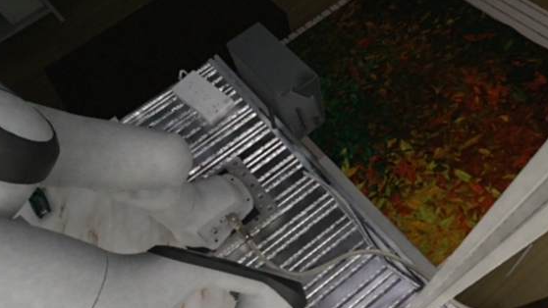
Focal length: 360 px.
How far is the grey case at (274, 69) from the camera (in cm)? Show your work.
True size ~ 35.7 cm
Endpoints: (249, 28), (312, 130)
Size in pixels = sqrt((312 - 249)**2 + (130 - 28)**2) = 120 px
Depth = focal length * true size / size in pixels = 360 * 35.7 / 120 = 107.1 cm
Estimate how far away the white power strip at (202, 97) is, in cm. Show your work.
True size ~ 10.2 cm
Endpoints: (193, 109), (213, 85)
Size in pixels = sqrt((213 - 193)**2 + (109 - 85)**2) = 31 px
Depth = focal length * true size / size in pixels = 360 * 10.2 / 31 = 118.5 cm
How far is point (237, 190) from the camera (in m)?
0.934
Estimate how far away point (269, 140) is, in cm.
106.5
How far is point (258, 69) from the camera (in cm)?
103.0
